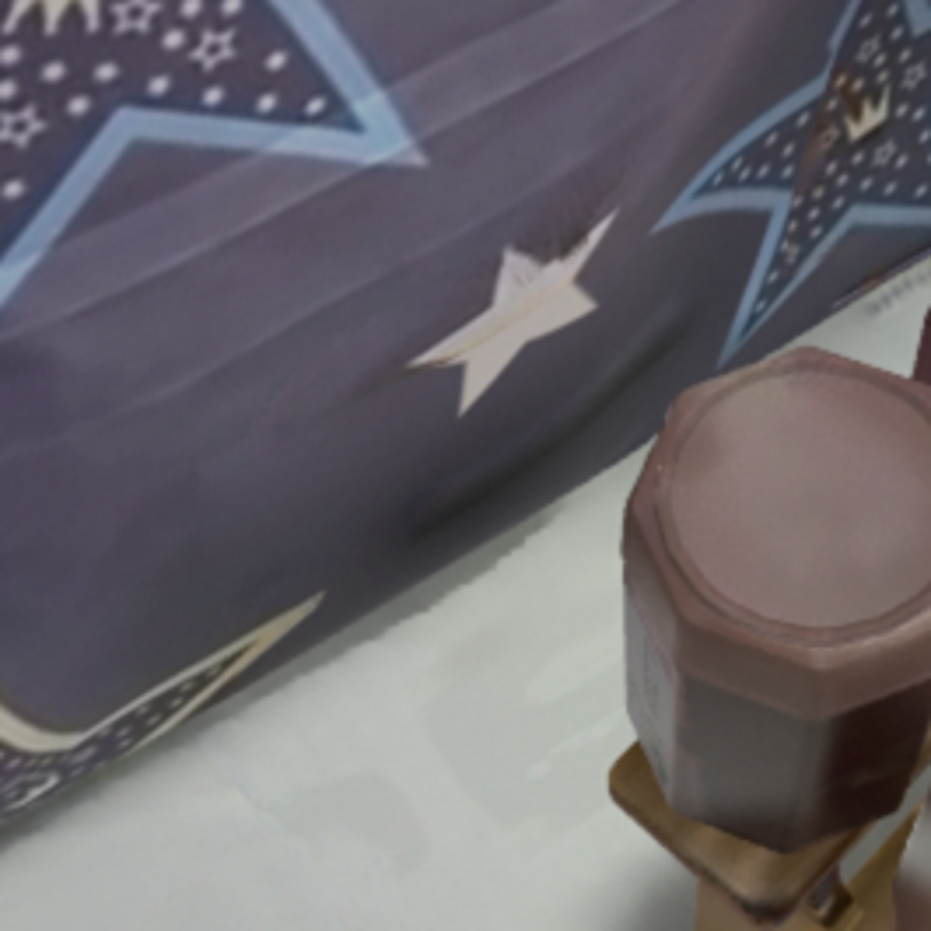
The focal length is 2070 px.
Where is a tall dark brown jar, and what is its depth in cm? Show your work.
Position in the image: (747, 764)
Endpoints: (626, 684), (913, 776)
Apparent span = sqrt((913 - 626)^2 + (776 - 684)^2) = 301 px
Actual span: about 6.5 cm
Depth = focal length * actual span / apparent span = 2070 * 6.5 / 301 = 44.7 cm
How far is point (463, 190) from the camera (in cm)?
47.9
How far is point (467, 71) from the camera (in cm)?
44.5
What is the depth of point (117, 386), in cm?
45.9
